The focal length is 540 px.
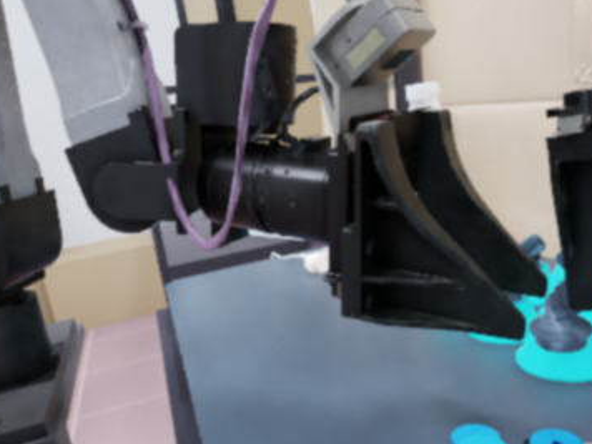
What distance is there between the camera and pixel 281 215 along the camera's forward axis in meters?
0.317

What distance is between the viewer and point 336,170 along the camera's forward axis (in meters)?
0.278

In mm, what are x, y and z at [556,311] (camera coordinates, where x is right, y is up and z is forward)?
(130, -45, 267)

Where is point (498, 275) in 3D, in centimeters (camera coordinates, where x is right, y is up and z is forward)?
(11.6, -3.1, 30.9)

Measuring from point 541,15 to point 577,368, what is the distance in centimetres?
37.4

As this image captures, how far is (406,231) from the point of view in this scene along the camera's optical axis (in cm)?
26.7

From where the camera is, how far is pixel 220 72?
0.321m

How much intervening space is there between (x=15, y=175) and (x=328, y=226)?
0.777 feet

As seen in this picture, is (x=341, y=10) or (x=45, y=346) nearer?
(x=341, y=10)

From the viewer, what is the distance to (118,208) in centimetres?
33.7

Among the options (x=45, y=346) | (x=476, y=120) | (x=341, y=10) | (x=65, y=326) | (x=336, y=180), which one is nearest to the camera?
(x=341, y=10)

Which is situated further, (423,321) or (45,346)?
(45,346)

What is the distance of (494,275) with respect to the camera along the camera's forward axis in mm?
310

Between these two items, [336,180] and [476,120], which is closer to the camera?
[336,180]

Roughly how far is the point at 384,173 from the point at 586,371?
8.33 inches

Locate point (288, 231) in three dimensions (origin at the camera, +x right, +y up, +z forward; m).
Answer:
(-0.004, -0.006, 0.325)

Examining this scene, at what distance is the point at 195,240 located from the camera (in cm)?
31.0

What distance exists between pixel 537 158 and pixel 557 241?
0.094 meters

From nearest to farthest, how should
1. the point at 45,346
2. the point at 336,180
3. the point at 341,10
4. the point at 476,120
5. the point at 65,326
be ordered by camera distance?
1. the point at 341,10
2. the point at 336,180
3. the point at 45,346
4. the point at 65,326
5. the point at 476,120

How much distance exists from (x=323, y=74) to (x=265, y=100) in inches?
2.25

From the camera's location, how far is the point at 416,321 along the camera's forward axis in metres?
0.268

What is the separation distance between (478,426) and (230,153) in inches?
8.61

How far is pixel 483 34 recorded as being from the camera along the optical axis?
638 mm
